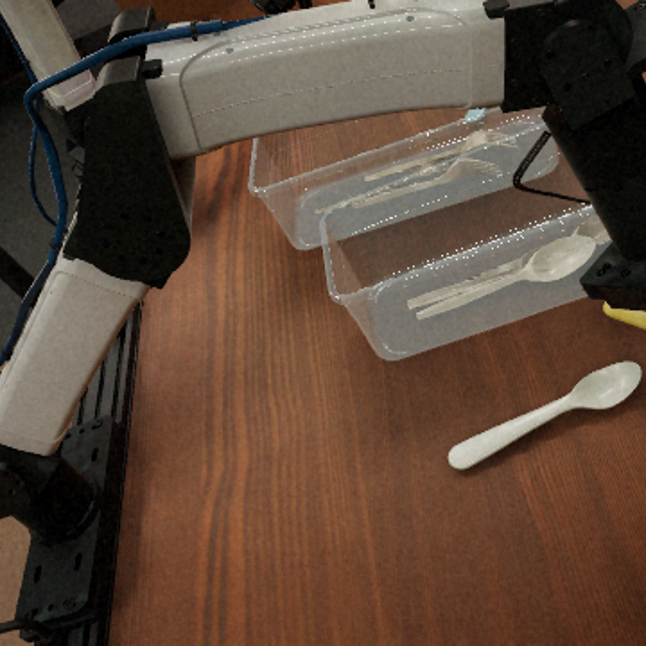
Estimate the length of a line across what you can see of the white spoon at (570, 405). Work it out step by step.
Real size ≈ 15.8 cm
Edges: (452, 465), (642, 370)
Size in the image = √((642 − 452)² + (465 − 370)²) = 212 px
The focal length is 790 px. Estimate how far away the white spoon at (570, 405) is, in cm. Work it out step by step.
Distance = focal length × real size / size in the image = 790 × 15.8 / 212 = 58.9 cm
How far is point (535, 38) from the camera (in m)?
0.389
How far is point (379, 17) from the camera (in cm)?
39.8
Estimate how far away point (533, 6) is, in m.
0.378
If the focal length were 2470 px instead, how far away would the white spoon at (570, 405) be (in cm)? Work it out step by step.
Distance = focal length × real size / size in the image = 2470 × 15.8 / 212 = 184.1 cm
